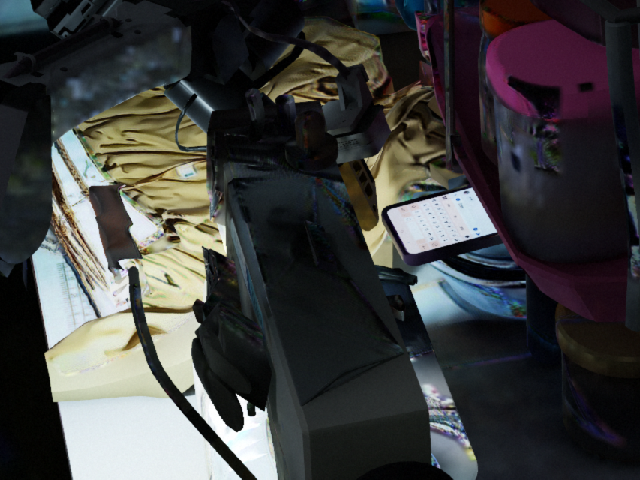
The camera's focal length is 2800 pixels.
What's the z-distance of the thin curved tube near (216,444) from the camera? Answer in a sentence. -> The thin curved tube near (216,444) sits 2.03 meters from the camera.
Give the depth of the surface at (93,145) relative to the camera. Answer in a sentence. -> The surface at (93,145) is at a depth of 2.54 meters.
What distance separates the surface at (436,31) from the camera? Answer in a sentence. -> From the viewpoint of this photo, the surface at (436,31) is 2.32 meters away.
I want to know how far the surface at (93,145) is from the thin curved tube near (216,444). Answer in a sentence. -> The segment joining the surface at (93,145) and the thin curved tube near (216,444) has a length of 0.57 meters.
